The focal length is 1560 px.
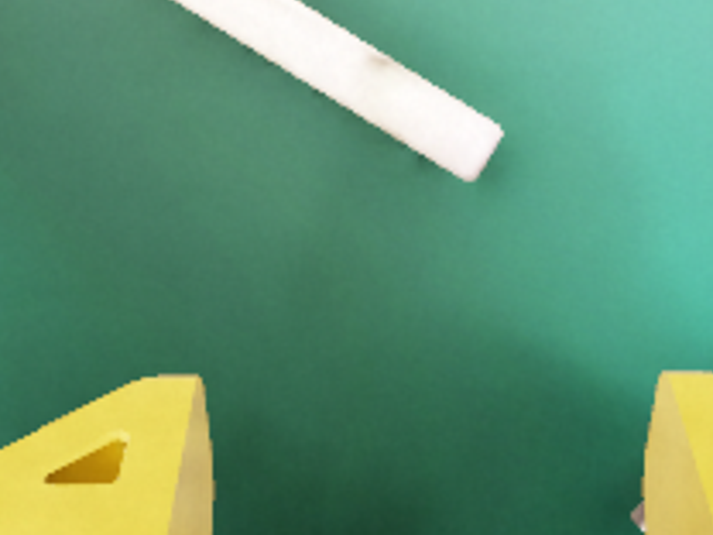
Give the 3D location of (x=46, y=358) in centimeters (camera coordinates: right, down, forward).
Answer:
(-2.9, 0.8, 14.5)

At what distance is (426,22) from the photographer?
138 mm

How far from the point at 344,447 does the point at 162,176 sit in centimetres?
3.0

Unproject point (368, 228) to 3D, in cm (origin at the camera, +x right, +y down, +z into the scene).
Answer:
(0.1, -0.4, 14.1)

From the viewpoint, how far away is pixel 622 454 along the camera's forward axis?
14.2cm

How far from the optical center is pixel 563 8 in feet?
0.449

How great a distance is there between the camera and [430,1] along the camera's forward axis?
0.138 meters

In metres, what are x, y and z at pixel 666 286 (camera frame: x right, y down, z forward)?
(0.028, 0.002, 0.139)

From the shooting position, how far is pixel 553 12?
0.449ft

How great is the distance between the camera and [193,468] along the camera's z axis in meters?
0.106

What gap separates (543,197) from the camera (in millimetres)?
139

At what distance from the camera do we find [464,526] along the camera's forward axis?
0.144 metres

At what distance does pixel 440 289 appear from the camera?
0.141m
